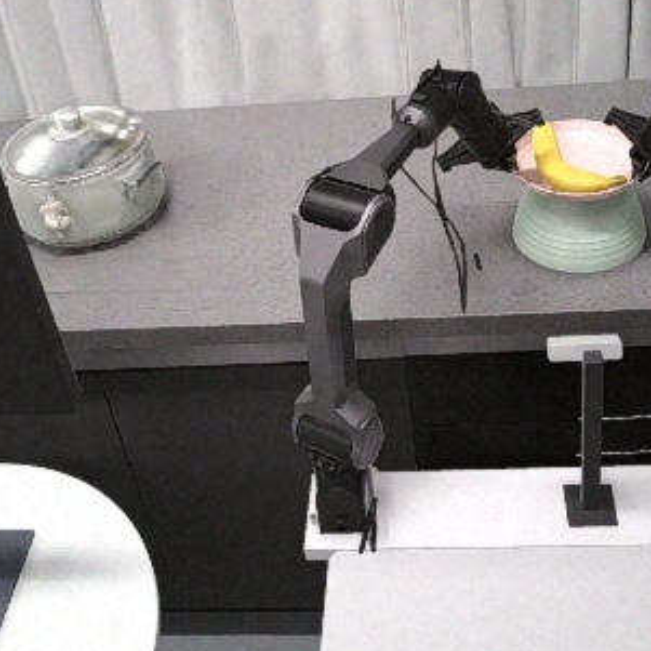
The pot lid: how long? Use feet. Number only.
0.8
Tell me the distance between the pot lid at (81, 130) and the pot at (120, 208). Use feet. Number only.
0.5
